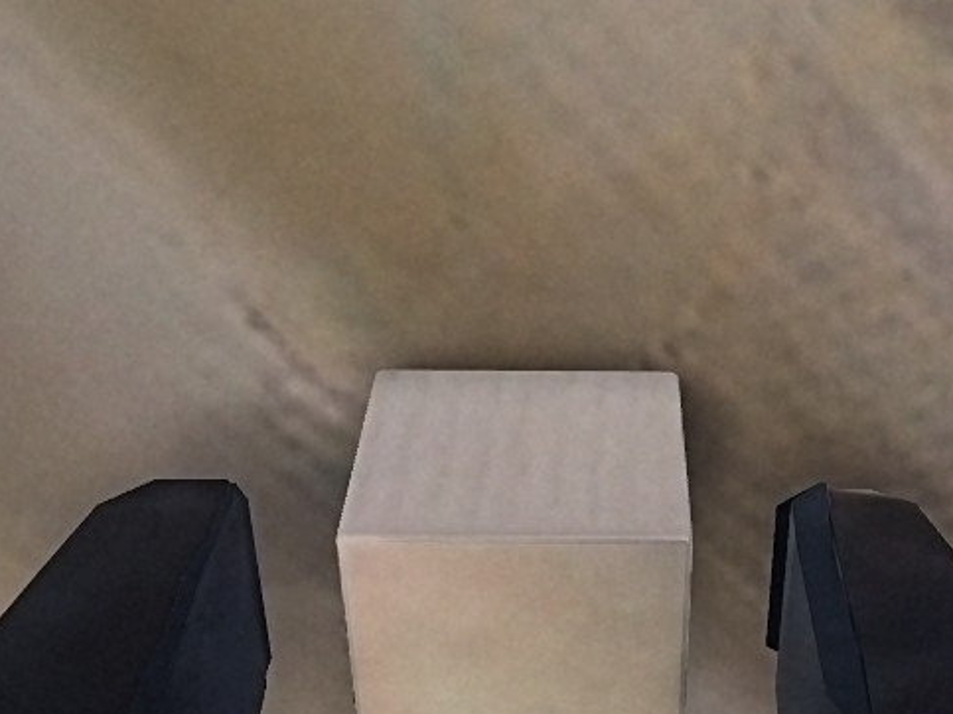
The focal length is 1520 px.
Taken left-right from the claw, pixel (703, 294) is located 18 mm to the right.
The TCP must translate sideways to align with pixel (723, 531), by 21 mm to the right.
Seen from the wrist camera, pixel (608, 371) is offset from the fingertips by 9 mm to the right.
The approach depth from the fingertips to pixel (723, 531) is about 14 mm.
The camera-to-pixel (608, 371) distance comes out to 152 mm.
